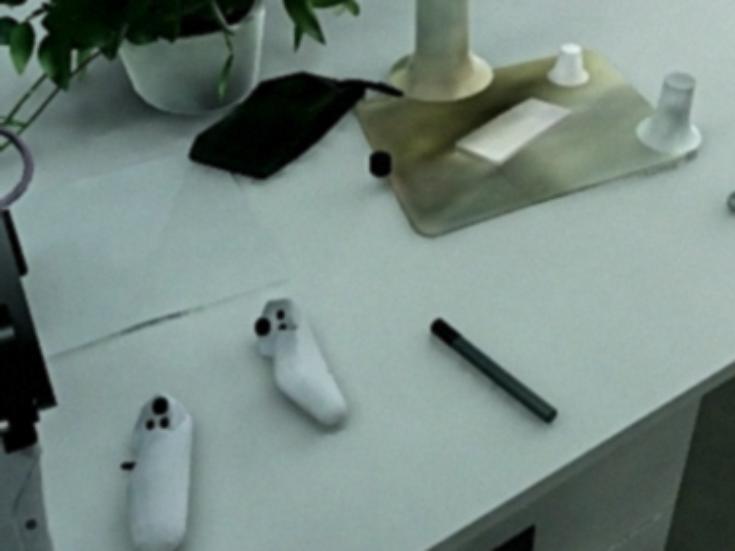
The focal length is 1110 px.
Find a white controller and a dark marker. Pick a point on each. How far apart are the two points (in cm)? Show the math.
White controller: at (163, 417), depth: about 92.2 cm
Dark marker: at (439, 324), depth: about 104.8 cm
Gap across the image: about 22.9 cm
Depth gap = 104.8 - 92.2 = 12.6 cm
Straight-line distance = sqrt(gap across the image^2 + depth gap^2) = sqrt(22.9^2 + 12.6^2) = 26.1 cm
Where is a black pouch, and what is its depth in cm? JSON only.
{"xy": [311, 105], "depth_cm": 127.5}
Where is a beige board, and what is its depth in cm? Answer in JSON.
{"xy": [558, 129], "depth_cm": 131.1}
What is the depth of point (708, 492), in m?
1.832
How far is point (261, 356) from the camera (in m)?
1.022
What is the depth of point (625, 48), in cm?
148.6
